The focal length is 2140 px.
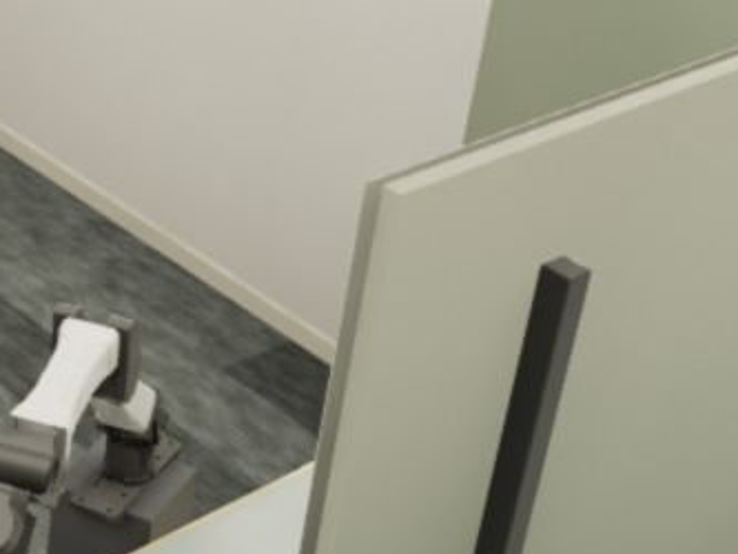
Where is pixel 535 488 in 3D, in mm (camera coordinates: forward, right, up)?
(1473, 114, -145)

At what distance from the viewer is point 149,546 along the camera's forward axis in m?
2.62

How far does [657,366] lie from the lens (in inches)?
62.61

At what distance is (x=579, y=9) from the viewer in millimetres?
3174

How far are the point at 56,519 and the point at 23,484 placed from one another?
574 mm

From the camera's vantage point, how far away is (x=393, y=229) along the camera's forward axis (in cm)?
124.4

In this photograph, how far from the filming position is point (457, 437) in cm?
141.2

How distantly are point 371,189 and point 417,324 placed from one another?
0.372 feet

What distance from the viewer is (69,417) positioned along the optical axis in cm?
221.3

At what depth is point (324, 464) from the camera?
4.367ft

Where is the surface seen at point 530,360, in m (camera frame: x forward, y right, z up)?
(1.417, 0.106, -0.055)

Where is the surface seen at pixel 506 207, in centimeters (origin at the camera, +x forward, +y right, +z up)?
(132.6, 8.4, 4.3)

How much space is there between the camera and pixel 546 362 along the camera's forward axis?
4.621 feet

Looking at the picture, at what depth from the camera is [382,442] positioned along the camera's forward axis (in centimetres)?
134.1
